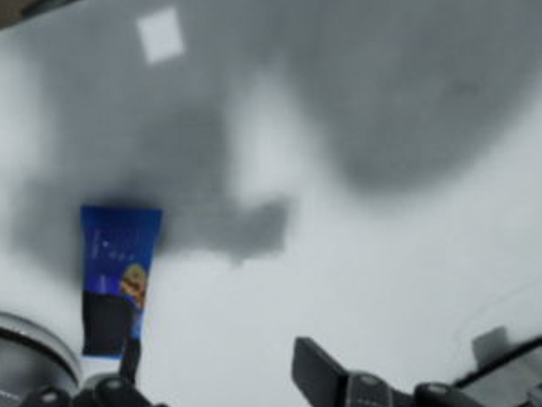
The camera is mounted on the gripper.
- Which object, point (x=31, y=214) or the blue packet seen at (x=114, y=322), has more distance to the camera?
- The blue packet seen at (x=114, y=322).
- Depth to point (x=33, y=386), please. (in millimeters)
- 178 millimeters.
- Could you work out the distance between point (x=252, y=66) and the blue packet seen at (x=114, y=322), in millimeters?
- 182 millimeters.
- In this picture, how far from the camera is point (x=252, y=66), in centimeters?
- 20.9 centimeters.
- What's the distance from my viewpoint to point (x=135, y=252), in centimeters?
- 21.2 centimeters.
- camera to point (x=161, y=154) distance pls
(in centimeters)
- 20.8 centimeters.
